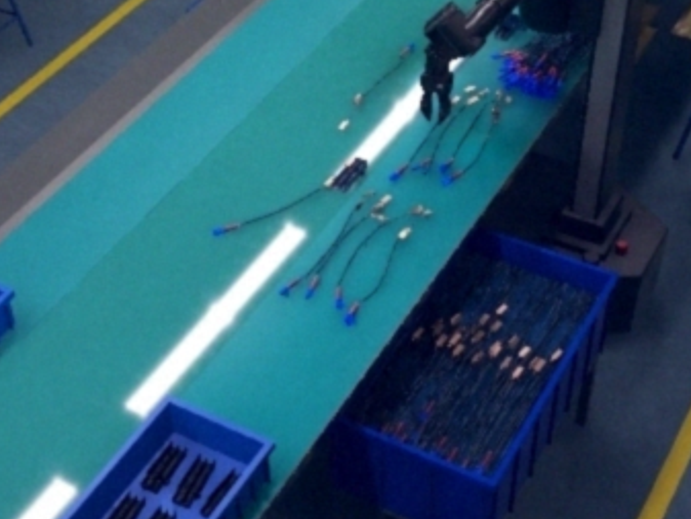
Is the blue crate at (363, 468) at a shallower depth than the point at (415, 48)?
Answer:
Yep
Which one is farther, camera-wise: the point at (501, 394) or the point at (657, 300)? Answer in a sentence.
Answer:
It would be the point at (657, 300).
What is the depth value of the point at (318, 23) in meters? Tell me briefly.
Answer:
4.2 m.
i need the depth for the point at (316, 286)
(in meters) Tell me briefly.
Answer:
About 3.3 m.
